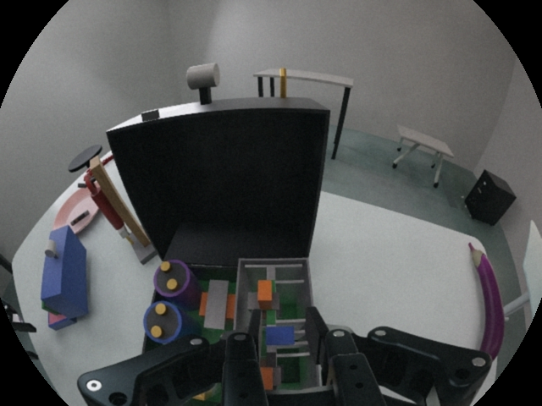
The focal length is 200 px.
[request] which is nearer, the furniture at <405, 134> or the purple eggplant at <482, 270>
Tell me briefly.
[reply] The purple eggplant is closer to the camera.
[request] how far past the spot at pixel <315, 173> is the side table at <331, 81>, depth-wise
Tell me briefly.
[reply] The side table at <331, 81> is farther by 110.6 cm.
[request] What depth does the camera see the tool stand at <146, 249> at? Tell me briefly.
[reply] I'd estimate 27.0 cm.
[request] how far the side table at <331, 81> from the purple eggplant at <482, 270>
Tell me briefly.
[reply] I'd say 150.5 cm.
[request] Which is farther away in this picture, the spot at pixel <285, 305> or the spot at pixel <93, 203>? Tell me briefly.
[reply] It would be the spot at pixel <93, 203>.
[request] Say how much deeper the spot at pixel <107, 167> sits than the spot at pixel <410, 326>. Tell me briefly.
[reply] I'd say 28.9 cm.
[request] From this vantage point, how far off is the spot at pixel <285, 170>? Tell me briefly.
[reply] I'd estimate 22.6 cm.
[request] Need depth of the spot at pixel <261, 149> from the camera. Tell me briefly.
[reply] The camera is 21.0 cm from the spot at pixel <261, 149>.
